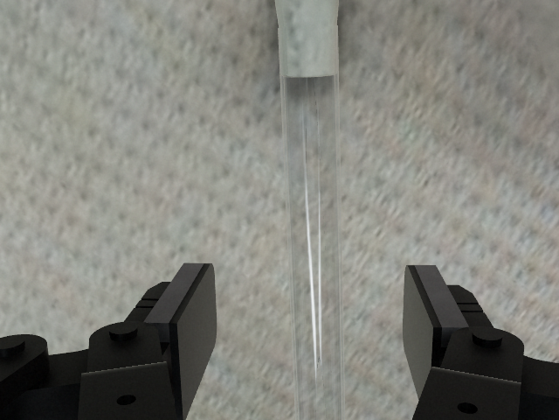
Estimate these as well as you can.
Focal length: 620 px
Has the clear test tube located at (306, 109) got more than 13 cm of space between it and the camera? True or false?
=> True
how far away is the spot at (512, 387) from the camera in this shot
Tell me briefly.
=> It's about 8.3 cm away.
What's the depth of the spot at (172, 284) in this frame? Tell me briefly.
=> Maybe 13.7 cm.
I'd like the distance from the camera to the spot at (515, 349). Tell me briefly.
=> I'd say 10.4 cm.
